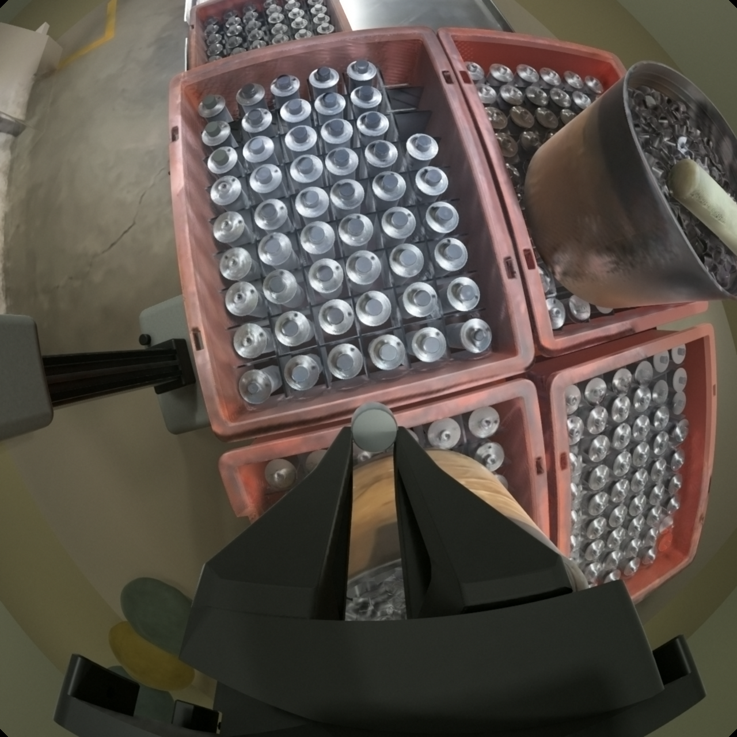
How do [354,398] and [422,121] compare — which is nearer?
[354,398]

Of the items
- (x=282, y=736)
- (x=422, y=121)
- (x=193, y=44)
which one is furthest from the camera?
(x=193, y=44)

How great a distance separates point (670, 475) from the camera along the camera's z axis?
1.224 ft

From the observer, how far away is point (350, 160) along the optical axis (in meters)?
0.311

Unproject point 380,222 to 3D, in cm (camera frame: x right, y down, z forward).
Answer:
(1.2, -14.4, 33.1)

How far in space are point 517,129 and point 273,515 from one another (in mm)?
460

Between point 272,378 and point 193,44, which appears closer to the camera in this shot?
point 272,378

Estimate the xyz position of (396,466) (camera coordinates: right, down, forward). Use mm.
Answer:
(9, 32, 112)

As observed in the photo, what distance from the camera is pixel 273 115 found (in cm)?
32.3

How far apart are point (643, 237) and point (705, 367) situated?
302 millimetres

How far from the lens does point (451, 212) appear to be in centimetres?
30.8

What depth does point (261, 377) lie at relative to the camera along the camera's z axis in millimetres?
324

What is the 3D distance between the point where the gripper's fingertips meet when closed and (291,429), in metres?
0.184

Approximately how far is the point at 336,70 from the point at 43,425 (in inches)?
23.86

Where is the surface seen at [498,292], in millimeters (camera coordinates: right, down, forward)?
(122, -72, 314)

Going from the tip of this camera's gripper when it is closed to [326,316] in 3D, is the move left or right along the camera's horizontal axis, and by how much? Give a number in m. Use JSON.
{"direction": "left", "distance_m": 0.040}

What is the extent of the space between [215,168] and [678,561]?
840mm

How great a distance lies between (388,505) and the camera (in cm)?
22.4

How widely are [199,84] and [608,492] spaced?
695 mm

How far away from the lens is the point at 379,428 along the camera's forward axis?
0.364 feet

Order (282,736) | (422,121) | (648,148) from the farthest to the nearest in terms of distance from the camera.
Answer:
(422,121), (648,148), (282,736)

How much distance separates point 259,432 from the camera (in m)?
0.290

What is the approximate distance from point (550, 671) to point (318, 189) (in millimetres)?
361

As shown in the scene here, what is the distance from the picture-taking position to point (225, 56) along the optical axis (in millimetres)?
464

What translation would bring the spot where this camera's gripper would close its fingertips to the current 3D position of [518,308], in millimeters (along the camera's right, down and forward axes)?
(130, -77, 170)

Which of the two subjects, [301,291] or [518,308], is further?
[301,291]

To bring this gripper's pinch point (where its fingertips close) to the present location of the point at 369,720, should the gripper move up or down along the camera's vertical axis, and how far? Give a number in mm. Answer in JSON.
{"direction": "down", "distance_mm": 20}
